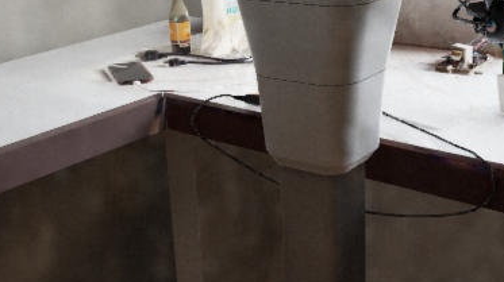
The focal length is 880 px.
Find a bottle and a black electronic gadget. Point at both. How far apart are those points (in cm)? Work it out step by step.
Bottle: pixel (179, 22), depth ≈ 207.7 cm
Black electronic gadget: pixel (139, 72), depth ≈ 194.5 cm
Gap across the image ≈ 15.1 cm
Depth gap = 207.7 - 194.5 = 13.2 cm
Total distance = √(gap across the image² + depth gap²) = √(15.1² + 13.2²) = 20.1 cm
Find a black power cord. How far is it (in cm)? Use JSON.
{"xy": [147, 57], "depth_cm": 205.9}
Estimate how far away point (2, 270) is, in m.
2.25
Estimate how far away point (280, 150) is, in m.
1.29
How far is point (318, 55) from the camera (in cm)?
118.6
